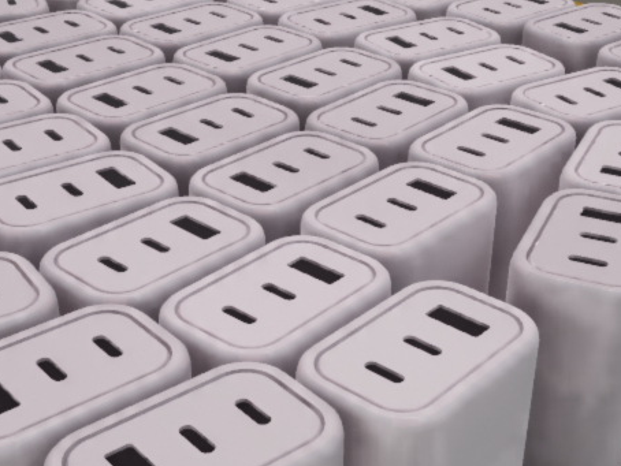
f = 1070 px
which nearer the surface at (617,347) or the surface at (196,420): The surface at (196,420)
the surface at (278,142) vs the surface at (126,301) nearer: The surface at (126,301)
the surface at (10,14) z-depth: 353 mm
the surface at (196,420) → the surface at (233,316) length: 32 mm
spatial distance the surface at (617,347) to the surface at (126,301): 95 mm
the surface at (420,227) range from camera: 225 mm
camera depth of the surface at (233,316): 196 mm
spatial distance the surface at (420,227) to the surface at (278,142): 54 mm
